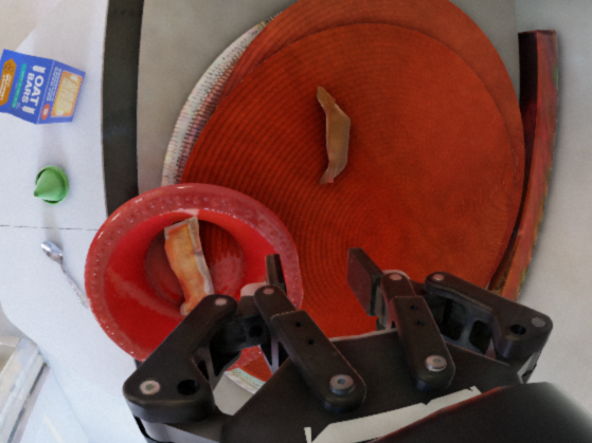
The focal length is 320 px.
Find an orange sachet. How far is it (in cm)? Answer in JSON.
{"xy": [193, 269], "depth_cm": 22.5}
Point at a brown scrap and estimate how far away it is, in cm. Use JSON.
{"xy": [340, 118], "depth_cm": 21.9}
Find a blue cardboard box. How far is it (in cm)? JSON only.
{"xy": [38, 85], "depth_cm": 32.9}
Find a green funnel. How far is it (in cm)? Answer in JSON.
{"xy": [54, 178], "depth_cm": 45.7}
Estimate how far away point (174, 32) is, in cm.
21.2
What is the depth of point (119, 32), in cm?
20.5
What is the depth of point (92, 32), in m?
0.445
